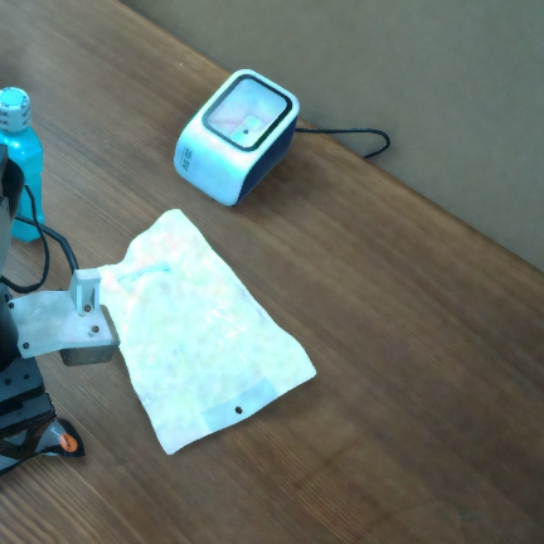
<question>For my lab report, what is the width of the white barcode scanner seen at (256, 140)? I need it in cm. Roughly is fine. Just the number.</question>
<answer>14</answer>
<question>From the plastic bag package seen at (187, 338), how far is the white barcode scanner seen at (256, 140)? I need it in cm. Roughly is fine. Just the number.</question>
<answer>26</answer>
